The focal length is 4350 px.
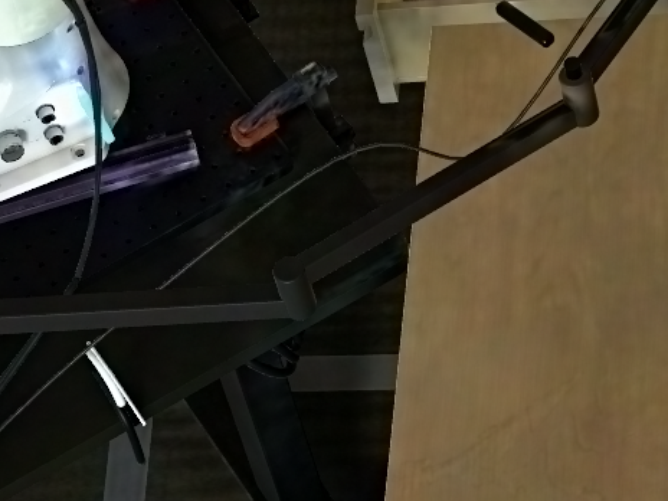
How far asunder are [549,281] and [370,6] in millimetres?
640

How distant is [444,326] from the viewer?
146.70 inches

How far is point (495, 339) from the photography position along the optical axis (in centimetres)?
370.8

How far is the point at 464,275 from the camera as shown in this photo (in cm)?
375.5

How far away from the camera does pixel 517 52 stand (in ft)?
12.775

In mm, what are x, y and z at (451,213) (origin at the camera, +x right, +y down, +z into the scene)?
(103, -32, 3798)

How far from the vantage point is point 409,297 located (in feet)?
12.309

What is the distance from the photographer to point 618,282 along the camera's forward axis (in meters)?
3.719

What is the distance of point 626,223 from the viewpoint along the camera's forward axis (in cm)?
375.5

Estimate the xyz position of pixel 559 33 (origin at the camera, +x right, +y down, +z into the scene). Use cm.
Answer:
(20.2, -19.4, 389.8)

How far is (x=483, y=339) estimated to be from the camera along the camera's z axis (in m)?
3.710

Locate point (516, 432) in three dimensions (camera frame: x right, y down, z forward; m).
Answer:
(0.153, 0.153, 3.645)

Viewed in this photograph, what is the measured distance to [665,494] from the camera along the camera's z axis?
11.745 ft

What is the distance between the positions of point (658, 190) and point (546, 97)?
0.152m
